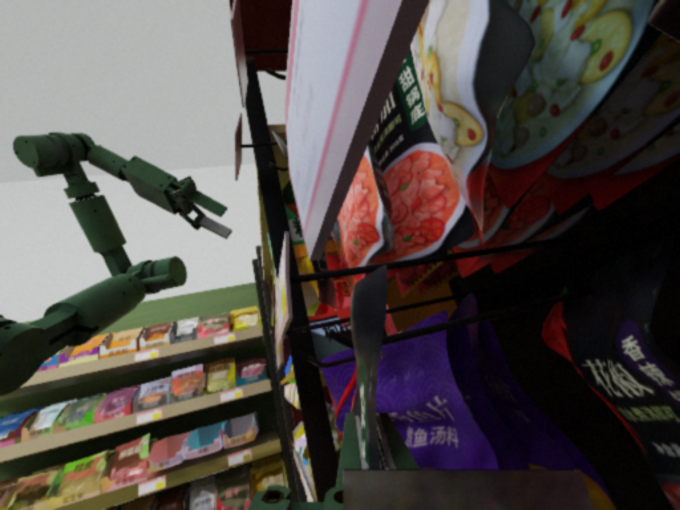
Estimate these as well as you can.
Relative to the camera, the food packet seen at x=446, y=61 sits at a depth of 12 cm.
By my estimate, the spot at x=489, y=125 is 12 cm from the camera.
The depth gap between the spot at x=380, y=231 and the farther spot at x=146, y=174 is 40 cm.
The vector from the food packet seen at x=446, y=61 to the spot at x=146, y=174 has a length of 66 cm.
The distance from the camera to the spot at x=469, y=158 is 16 cm.
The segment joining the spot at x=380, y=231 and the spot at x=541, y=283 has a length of 27 cm.
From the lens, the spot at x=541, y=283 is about 38 cm away.
